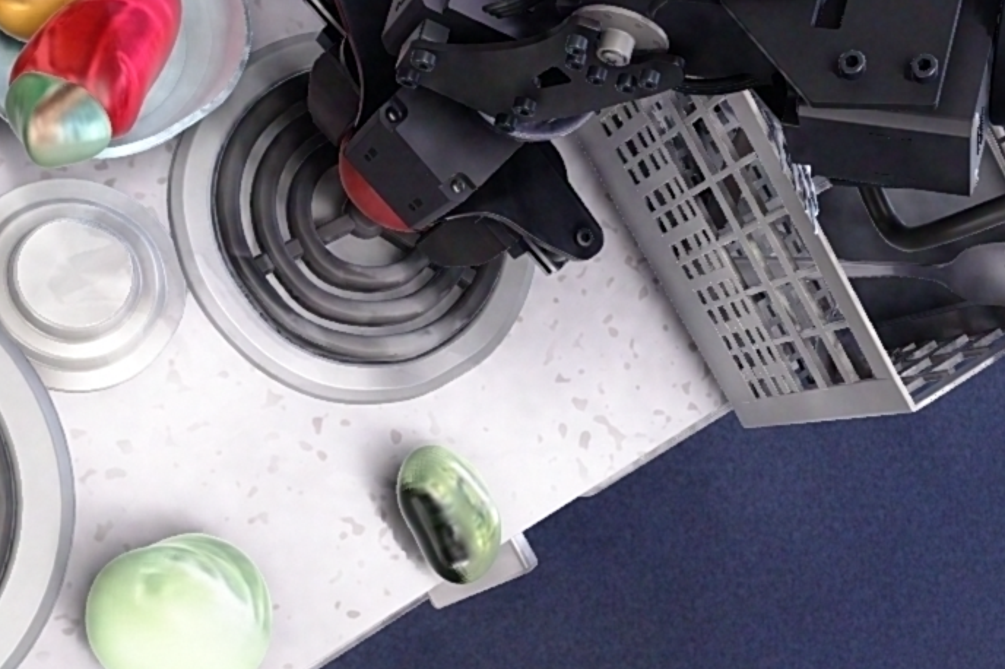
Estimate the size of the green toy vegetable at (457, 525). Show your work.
True size ≈ 4.6 cm
Edge pixels: (417, 448), (483, 574)
Apparent size = sqrt((483 - 417)^2 + (574 - 448)^2) = 142 px
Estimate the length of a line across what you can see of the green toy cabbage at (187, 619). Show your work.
True size ≈ 5.1 cm
Edge pixels: (93, 651), (268, 593)
Apparent size = sqrt((268 - 93)^2 + (651 - 593)^2) = 184 px
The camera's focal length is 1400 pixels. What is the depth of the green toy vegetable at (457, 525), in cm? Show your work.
Depth = focal length * true size / apparent size = 1400 * 4.6 / 142 = 45.4 cm
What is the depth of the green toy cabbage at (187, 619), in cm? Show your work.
Depth = focal length * true size / apparent size = 1400 * 5.1 / 184 = 38.8 cm
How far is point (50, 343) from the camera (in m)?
0.42
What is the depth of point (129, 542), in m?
0.43
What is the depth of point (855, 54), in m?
0.24
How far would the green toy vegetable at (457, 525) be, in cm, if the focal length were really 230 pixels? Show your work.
Depth = focal length * true size / apparent size = 230 * 4.6 / 142 = 7.5 cm
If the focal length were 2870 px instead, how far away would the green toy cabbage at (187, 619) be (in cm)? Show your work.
Depth = focal length * true size / apparent size = 2870 * 5.1 / 184 = 79.5 cm
